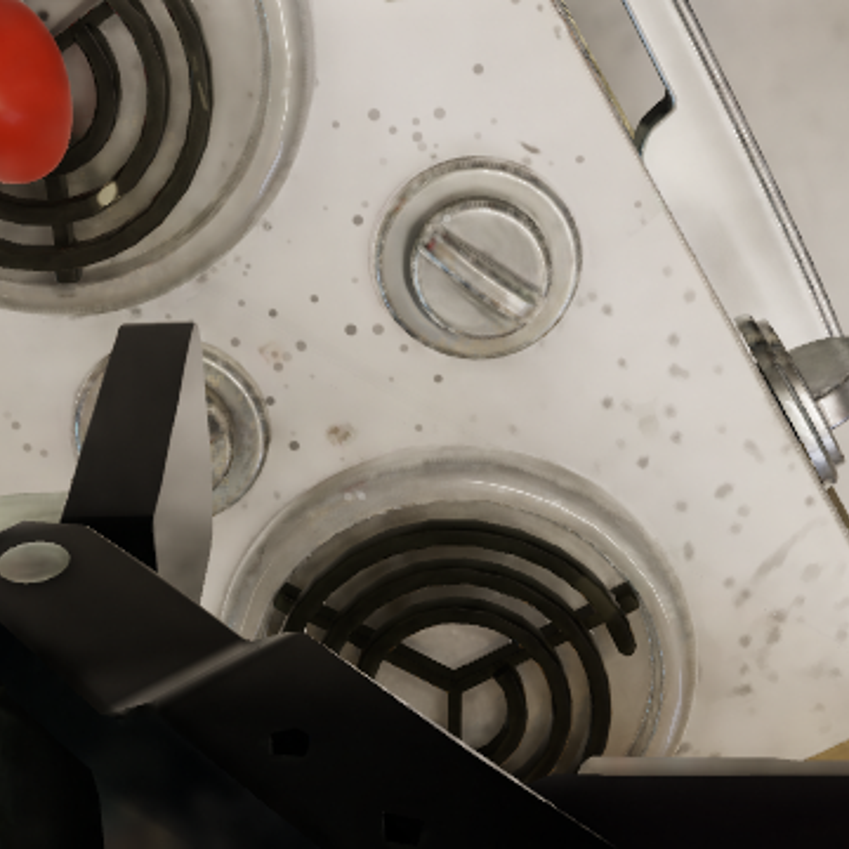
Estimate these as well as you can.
In the pointing direction, the distance still to close between the jaws and the red fruit at (x=8, y=123) is 21.3 centimeters.
The lateral offset of the red fruit at (x=8, y=123) from the gripper fingertips is 10.8 centimeters to the left.
To grasp the spot at pixel (x=762, y=168), the jaws have to slide right.
Along the camera's viewing axis, the stove knob at (x=491, y=274) is 42.6 centimeters out.
In the pointing direction, the distance still to close between the jaws and the spot at pixel (x=762, y=168) is 38.7 centimeters.
